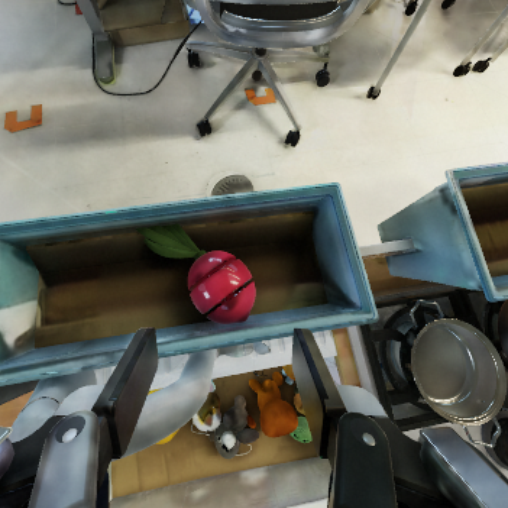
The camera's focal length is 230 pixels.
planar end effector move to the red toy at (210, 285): left: 12mm; up: 2mm
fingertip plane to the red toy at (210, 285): 50mm
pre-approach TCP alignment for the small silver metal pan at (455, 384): right: 258mm; down: 160mm
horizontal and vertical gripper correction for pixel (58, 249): left: 135mm; up: 17mm
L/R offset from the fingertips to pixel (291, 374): right: 90mm
